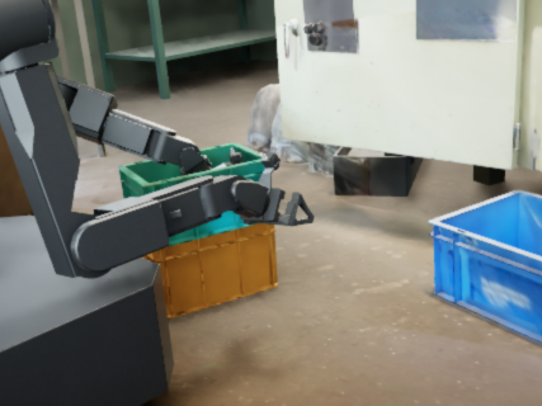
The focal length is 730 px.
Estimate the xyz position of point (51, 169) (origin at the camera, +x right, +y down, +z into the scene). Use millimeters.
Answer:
(-331, -51, 1108)

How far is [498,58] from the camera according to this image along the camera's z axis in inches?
66.65

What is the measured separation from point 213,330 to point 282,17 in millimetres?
938

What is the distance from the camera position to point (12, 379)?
1.097 meters

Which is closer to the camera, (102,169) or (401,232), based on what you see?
(401,232)

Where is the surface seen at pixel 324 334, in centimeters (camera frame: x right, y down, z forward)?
(11.3, 27.8, 155.4)

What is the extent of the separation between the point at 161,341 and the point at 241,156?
0.561m

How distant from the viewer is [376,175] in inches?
92.70

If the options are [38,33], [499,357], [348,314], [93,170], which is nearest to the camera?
[38,33]

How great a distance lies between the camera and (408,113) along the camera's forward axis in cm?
189.1

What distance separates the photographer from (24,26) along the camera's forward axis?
1.061 meters

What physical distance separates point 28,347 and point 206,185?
410mm

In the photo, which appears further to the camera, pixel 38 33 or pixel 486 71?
pixel 486 71

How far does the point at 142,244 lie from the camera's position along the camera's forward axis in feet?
3.914

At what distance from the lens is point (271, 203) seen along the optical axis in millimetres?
1415

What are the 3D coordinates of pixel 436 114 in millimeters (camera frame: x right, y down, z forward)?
(414, -222, 1839)

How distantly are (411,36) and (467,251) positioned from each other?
1.910ft

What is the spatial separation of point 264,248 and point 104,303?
2.014 ft

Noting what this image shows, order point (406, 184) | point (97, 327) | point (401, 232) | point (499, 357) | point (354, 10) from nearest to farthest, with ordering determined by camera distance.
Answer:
1. point (97, 327)
2. point (499, 357)
3. point (354, 10)
4. point (401, 232)
5. point (406, 184)

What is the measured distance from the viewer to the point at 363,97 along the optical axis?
196.6 centimetres

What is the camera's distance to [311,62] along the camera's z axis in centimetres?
204.6

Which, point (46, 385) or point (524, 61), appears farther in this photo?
point (524, 61)

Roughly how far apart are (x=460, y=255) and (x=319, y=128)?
2.165 feet
